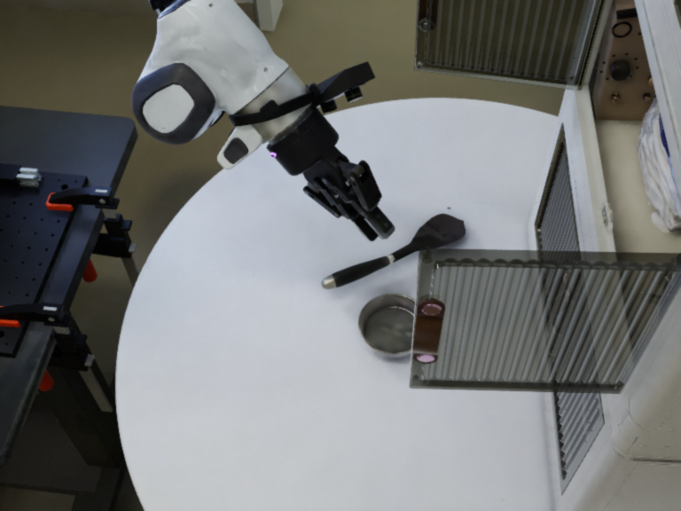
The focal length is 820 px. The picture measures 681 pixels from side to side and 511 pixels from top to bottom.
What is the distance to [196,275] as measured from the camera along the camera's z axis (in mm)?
1187

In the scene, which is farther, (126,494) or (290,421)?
(126,494)

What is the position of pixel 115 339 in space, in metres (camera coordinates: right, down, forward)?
(-0.538, 0.201, 1.960)

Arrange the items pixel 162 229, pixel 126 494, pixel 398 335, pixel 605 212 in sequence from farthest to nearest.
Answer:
pixel 162 229, pixel 126 494, pixel 398 335, pixel 605 212

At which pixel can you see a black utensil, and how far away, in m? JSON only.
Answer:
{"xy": [443, 229], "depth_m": 1.204}

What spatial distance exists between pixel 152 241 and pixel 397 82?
2.865 feet

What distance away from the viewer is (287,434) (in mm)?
1042

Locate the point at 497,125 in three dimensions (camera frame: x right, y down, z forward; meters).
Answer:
(0.258, -0.213, 1.342)

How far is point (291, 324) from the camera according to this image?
1136mm

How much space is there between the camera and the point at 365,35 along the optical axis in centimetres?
256.3

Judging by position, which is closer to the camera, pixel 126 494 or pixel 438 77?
pixel 126 494

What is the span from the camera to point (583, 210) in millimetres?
880

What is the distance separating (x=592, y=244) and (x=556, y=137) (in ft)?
0.797

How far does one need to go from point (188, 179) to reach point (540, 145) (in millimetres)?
1186

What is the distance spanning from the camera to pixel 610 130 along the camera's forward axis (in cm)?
95.2

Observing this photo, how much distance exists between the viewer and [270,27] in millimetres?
2571

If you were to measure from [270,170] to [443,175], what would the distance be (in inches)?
10.81

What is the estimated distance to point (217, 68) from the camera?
88.3cm
